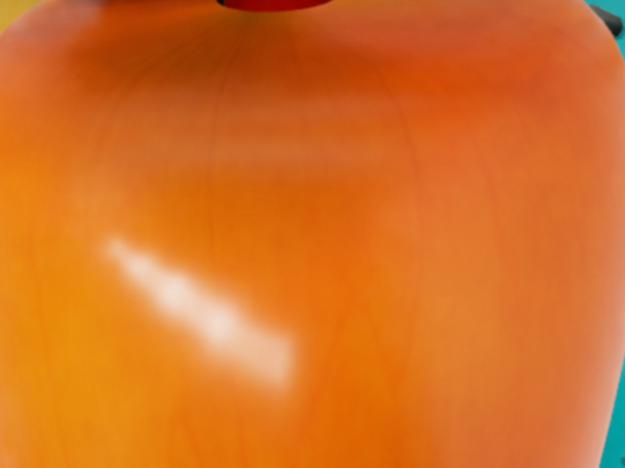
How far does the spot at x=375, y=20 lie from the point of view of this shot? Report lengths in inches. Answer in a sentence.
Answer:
The camera is separated from the spot at x=375, y=20 by 2.2 in.
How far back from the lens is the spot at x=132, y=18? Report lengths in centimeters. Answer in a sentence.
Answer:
The estimated depth of the spot at x=132, y=18 from the camera is 5.7 cm.
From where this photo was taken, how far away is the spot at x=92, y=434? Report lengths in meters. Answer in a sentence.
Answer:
Looking through the camera, the spot at x=92, y=434 is about 0.053 m away.
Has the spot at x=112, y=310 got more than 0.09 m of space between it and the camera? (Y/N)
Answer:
N
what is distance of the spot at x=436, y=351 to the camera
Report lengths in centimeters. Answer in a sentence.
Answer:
The spot at x=436, y=351 lies at roughly 5.0 cm from the camera.
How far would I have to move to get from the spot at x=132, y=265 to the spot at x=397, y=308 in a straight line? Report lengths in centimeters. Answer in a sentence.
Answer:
The real-world distance between the spot at x=132, y=265 and the spot at x=397, y=308 is approximately 1.1 cm.
